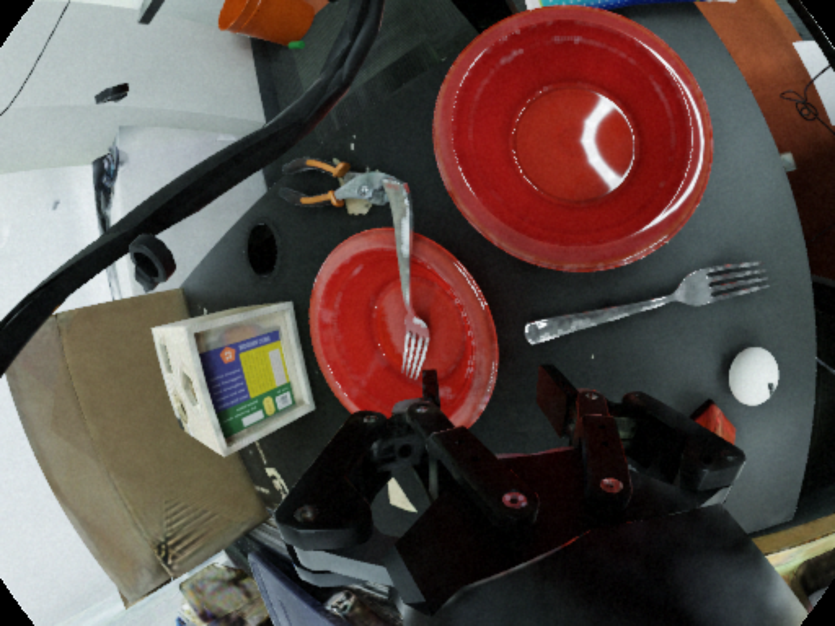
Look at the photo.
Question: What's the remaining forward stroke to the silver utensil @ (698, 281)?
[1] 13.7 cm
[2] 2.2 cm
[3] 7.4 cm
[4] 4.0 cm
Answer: 2

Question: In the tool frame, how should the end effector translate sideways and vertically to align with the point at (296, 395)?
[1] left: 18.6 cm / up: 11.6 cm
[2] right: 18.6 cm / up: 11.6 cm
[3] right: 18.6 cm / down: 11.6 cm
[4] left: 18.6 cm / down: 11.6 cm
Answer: 4

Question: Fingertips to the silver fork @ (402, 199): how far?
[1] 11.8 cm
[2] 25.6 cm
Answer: 1

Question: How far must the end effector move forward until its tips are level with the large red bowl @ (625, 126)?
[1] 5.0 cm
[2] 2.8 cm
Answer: 1

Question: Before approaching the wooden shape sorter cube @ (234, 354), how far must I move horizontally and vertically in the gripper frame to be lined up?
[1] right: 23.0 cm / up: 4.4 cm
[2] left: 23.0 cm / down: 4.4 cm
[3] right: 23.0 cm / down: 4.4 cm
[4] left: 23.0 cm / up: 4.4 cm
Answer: 2

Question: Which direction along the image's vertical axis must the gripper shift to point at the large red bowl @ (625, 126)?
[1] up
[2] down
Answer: 1

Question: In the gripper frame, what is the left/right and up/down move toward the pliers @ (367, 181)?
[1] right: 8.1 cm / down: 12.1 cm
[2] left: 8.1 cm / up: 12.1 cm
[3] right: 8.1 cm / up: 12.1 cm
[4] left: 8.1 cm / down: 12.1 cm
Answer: 2

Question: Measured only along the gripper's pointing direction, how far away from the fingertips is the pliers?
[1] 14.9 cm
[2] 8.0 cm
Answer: 1

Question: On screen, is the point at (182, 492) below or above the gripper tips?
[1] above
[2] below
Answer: 2

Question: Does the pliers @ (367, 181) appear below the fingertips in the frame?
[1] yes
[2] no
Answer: 2

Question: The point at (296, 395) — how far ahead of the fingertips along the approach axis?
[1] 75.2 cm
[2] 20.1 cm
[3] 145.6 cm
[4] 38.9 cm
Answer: 2

